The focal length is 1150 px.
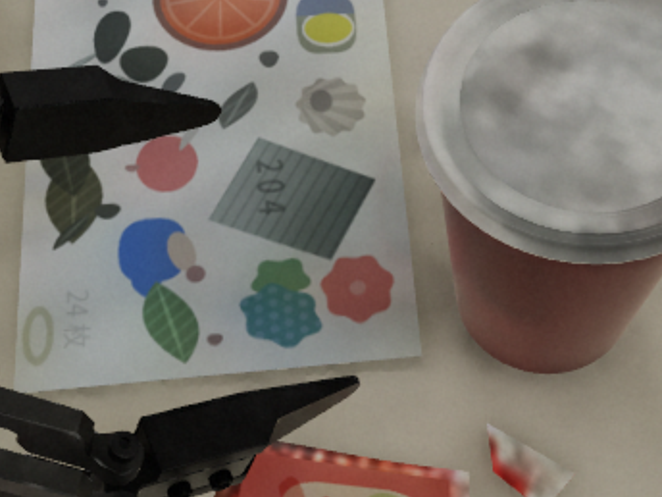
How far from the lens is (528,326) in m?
0.359

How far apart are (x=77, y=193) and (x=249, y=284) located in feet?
0.262

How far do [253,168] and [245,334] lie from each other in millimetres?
69

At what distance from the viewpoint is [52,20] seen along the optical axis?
1.592 ft

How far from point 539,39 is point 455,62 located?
24 millimetres

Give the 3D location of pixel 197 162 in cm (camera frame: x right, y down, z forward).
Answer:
(-5.2, -3.3, 44.9)

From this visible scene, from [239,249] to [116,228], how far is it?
49 millimetres

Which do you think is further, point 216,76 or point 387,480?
point 216,76

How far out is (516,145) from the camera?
0.303 m

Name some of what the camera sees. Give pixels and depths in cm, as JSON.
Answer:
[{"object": "small torn scrap", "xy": [514, 469], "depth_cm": 38.5}]

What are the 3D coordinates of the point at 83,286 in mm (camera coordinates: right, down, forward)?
(-93, 14, 428)

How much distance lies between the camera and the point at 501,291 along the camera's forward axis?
34.2 cm

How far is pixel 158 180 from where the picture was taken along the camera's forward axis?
1.464 feet

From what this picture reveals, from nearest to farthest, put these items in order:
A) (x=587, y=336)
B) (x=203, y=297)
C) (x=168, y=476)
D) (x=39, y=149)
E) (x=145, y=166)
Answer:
1. (x=168, y=476)
2. (x=39, y=149)
3. (x=587, y=336)
4. (x=203, y=297)
5. (x=145, y=166)

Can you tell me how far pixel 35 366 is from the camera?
0.414 metres

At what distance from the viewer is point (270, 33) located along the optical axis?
47.4 cm

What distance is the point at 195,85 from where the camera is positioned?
1.527 ft

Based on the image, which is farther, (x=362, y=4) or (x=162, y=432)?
(x=362, y=4)
